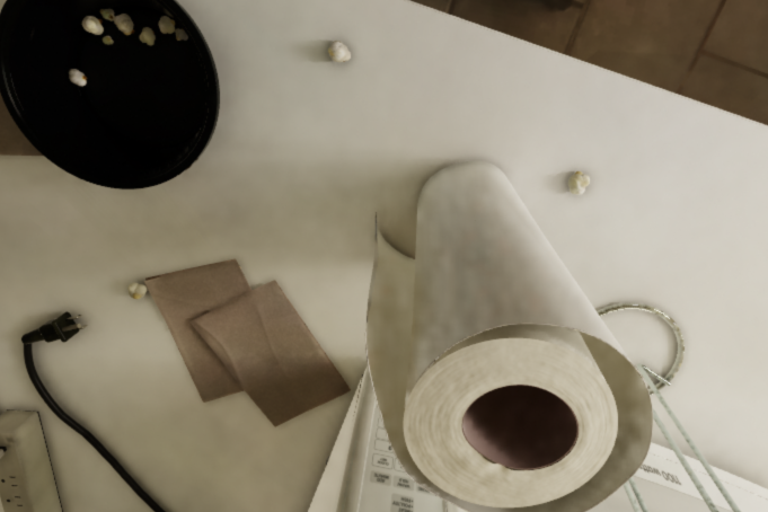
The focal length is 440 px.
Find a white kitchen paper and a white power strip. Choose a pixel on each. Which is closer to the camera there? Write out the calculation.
White kitchen paper: at (522, 363), depth: about 16.6 cm
White power strip: at (27, 478), depth: about 51.6 cm
Depths: 16.6 < 51.6
Answer: white kitchen paper
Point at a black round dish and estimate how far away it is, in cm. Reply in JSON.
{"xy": [114, 120], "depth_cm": 42.0}
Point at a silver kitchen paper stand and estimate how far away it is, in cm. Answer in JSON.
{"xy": [669, 319], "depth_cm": 47.1}
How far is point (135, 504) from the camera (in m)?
0.570
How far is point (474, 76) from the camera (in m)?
0.408
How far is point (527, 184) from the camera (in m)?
0.437
